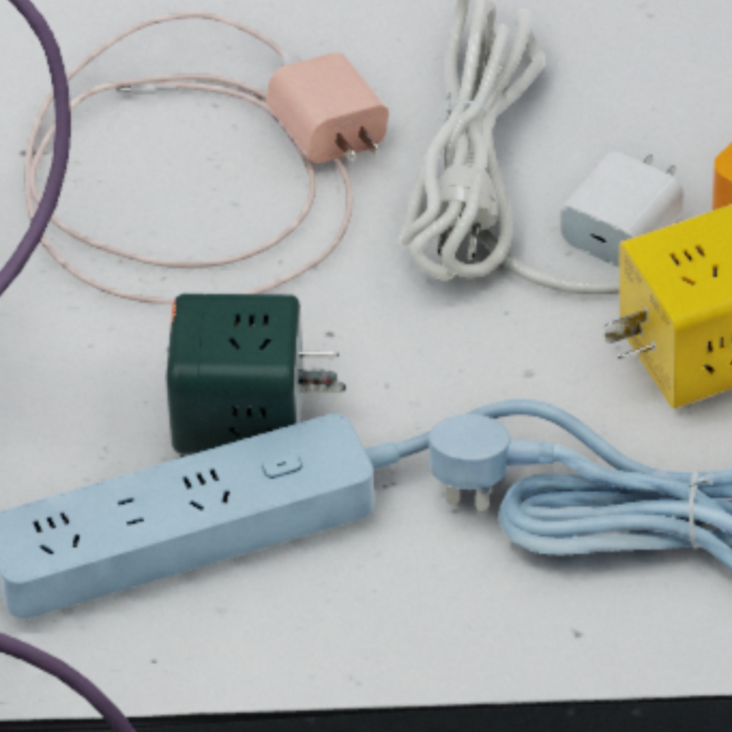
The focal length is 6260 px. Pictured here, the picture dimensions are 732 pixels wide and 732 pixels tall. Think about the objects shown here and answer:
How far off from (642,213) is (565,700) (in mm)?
273

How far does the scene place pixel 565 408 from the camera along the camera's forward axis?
2.859m

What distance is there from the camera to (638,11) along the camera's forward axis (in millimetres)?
3031

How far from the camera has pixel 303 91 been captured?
2.956 metres

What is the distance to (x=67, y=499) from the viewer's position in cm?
279.3

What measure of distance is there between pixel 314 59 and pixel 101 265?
0.147m

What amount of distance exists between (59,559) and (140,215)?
0.240 metres

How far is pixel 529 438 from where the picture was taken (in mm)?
2847

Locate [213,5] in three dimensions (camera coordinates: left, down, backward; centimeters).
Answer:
(7.4, -17.5, -304.3)

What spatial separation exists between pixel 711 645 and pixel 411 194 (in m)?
0.295

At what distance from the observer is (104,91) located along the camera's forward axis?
9.860ft

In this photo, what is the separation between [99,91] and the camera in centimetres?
299.0

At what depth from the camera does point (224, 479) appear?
2.798 m

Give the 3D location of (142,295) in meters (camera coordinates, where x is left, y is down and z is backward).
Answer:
(0.104, -0.033, -2.914)
